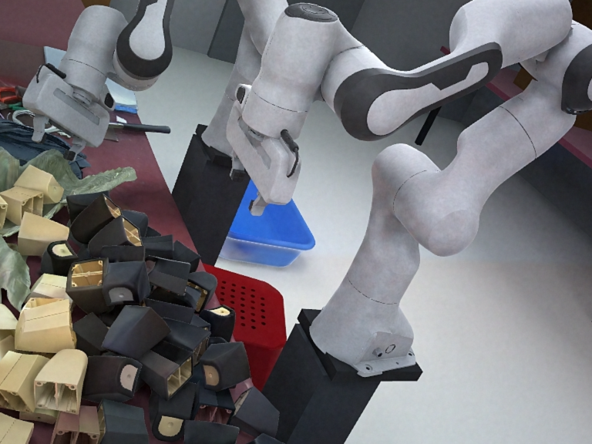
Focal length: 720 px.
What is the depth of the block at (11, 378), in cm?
90.9
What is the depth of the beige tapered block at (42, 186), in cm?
128.7
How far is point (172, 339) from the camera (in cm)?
104.6
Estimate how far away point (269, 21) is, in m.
1.681
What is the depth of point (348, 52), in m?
0.986
